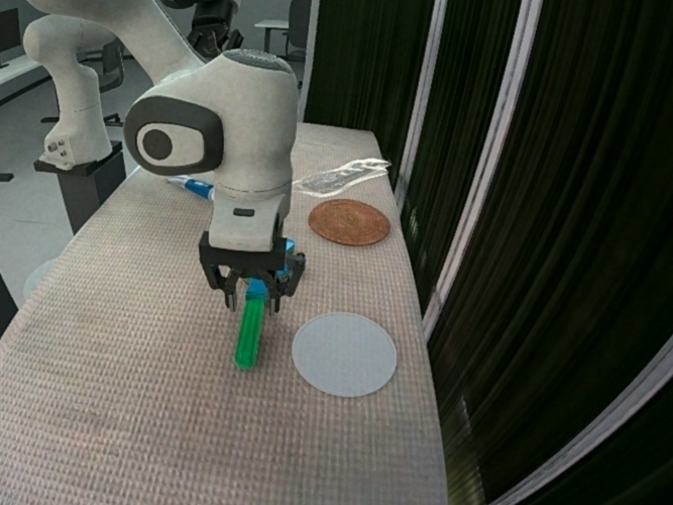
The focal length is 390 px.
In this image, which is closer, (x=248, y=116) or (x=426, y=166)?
(x=248, y=116)

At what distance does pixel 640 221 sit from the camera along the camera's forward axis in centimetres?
32.2

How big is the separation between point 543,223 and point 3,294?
38.09 inches

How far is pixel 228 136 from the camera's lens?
1.143 ft

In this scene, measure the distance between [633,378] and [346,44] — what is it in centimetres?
138.5

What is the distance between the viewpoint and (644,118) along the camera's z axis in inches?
12.18

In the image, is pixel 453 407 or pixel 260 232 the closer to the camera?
pixel 260 232

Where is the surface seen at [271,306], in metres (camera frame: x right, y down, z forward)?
(-0.089, 0.074, 0.531)

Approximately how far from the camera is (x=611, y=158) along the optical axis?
36.3cm

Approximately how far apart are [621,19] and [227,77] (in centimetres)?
44.7

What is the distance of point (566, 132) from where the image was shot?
17.71 inches

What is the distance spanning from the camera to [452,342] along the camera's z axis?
2.589 feet

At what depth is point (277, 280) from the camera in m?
0.526

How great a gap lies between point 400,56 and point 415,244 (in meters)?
0.611

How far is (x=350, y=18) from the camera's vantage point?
4.131ft

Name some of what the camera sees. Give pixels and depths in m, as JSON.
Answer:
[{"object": "flat round disc", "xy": [336, 337], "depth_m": 0.543}, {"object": "brown round woven coaster", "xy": [324, 220], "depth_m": 0.765}]

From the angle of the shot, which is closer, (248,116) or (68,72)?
(248,116)

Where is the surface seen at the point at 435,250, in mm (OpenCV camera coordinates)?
(246, -4, 954)
